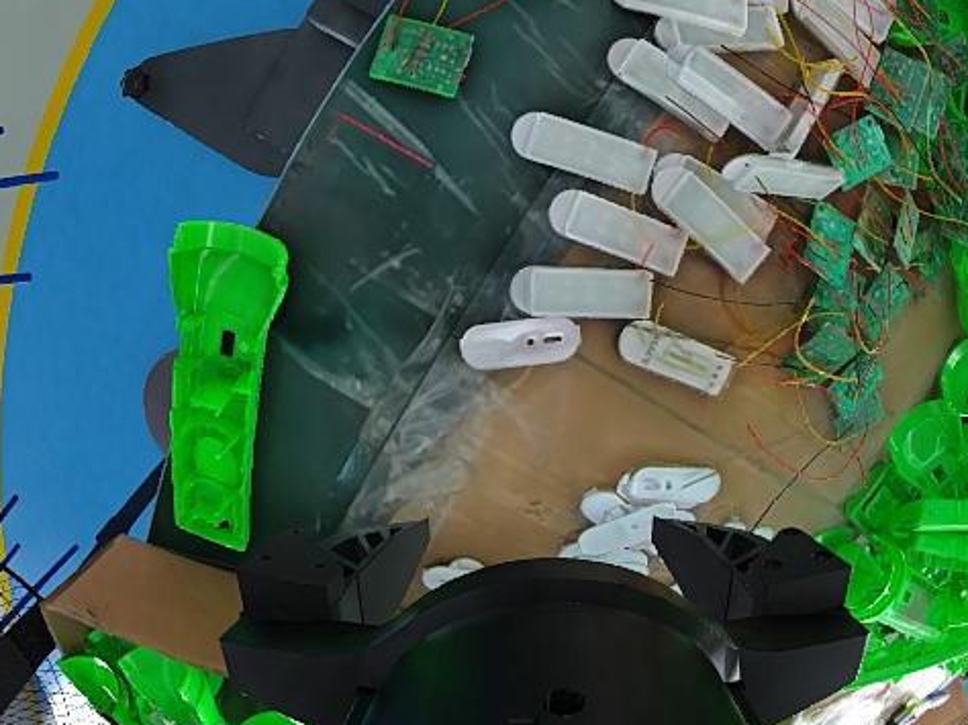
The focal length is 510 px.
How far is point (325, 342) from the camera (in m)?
0.21
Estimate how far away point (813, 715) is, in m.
0.35
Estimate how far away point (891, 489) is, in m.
0.26
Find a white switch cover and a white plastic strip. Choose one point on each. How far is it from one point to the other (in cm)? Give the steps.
White switch cover: pixel (476, 352), depth ≈ 21.3 cm
White plastic strip: pixel (542, 139), depth ≈ 19.4 cm
Difference across the image ≈ 8.9 cm
Depth difference = 21.3 − 19.4 = 1.9 cm
Distance = √(difference across the image² + depth difference²) = √(8.9² + 1.9²) = 9.1 cm
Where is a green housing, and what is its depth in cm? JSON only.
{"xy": [217, 278], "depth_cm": 18.9}
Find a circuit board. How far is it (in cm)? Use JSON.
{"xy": [862, 374], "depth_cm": 22.8}
